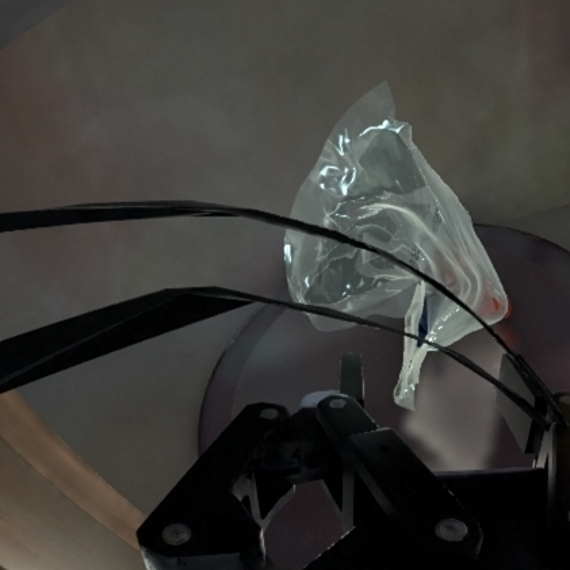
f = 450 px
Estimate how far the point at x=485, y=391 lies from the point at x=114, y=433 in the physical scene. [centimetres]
30.1
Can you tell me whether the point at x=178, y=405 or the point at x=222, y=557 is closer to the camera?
point at x=222, y=557
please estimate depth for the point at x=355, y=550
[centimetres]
7.0
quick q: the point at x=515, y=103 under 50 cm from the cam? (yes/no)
yes
